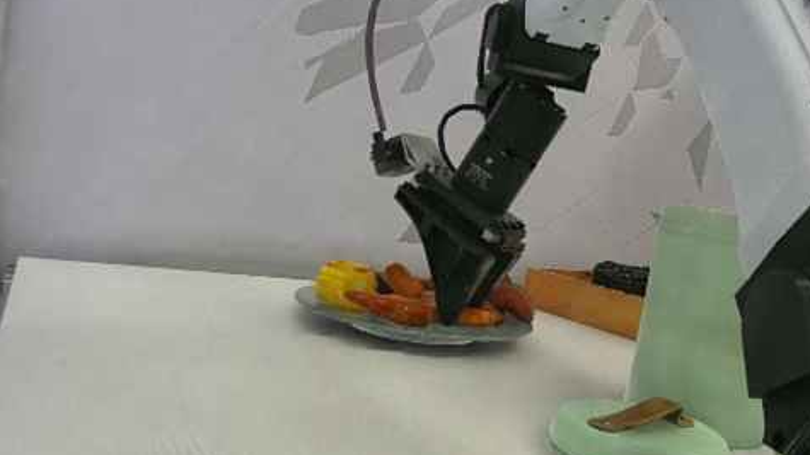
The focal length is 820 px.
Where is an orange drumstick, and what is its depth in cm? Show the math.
Position in the image: (413, 317)
Opposite edges: (346, 299), (431, 316)
Size in the image = sqrt((431 - 346)^2 + (316 - 299)^2) = 87 px
Real size ≈ 7.2 cm
Depth = focal length * real size / size in the image = 820 * 7.2 / 87 = 67.9 cm
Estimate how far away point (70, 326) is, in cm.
59.5
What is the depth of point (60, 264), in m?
0.814
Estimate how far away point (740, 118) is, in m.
0.326
